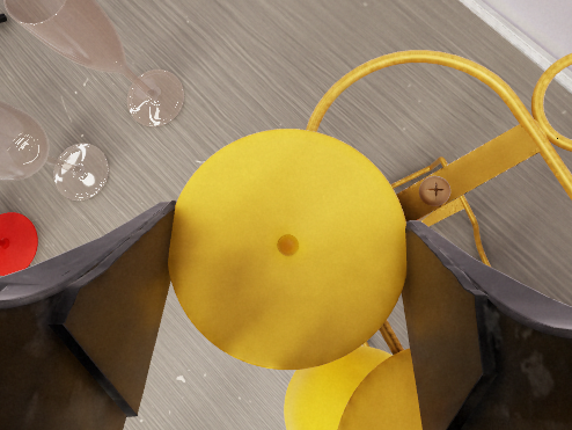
Query: From where this photo was taken, how far away is the gold wine glass rack at pixel (528, 136)?
A) 10.7 cm
B) 5.0 cm
C) 7.3 cm
D) 15.5 cm
Result: D
Query: Is it the case that the yellow wine glass at pixel (307, 268) lies farther from the camera than the clear wine glass at pixel (75, 31)?
A) No
B) Yes
Result: A
Query: Give me the depth of pixel (389, 147).
A) 32.5 cm
B) 49.8 cm
Result: B
Query: Estimate the camera's range to pixel (391, 103).
A) 145.2 cm
B) 29.6 cm
C) 85.5 cm
D) 50.3 cm
Result: D
Query: Say the depth of pixel (534, 327).
A) 4.2 cm
B) 7.4 cm
Result: B
Query: Which is the more faraway one, pixel (561, 188) or pixel (468, 67)?
A) pixel (561, 188)
B) pixel (468, 67)
Result: A
Query: What's the range from the camera to pixel (127, 119)?
A) 54.5 cm
B) 27.6 cm
C) 213.3 cm
D) 107.8 cm
Result: A
